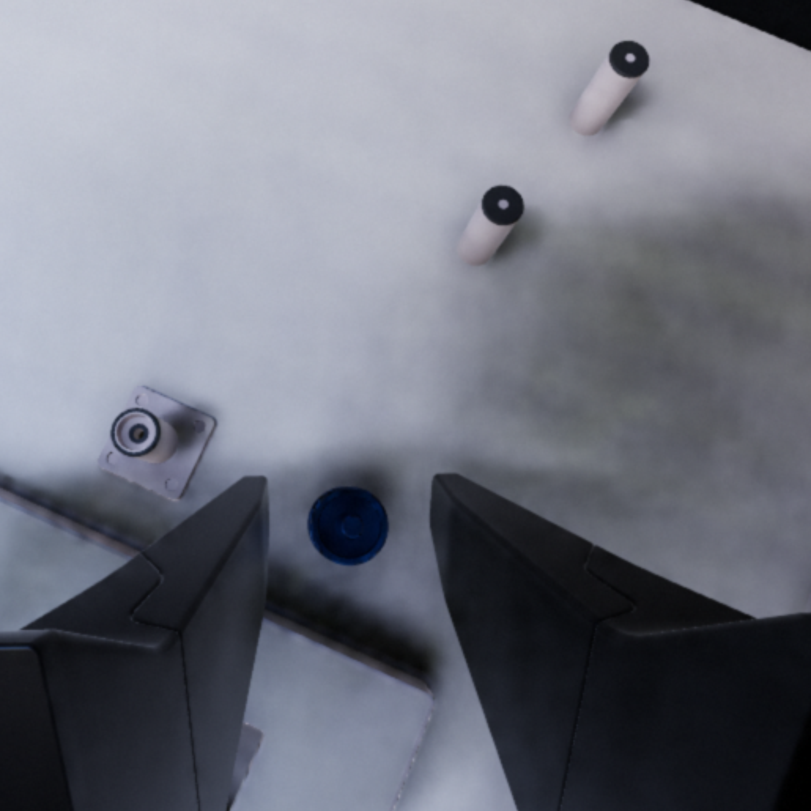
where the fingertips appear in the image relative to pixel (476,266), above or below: below
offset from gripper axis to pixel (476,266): 2.9 centimetres to the right, 3.6 centimetres up
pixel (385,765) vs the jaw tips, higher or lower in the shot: lower
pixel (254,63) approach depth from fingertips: 5.9 centimetres
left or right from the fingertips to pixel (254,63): left
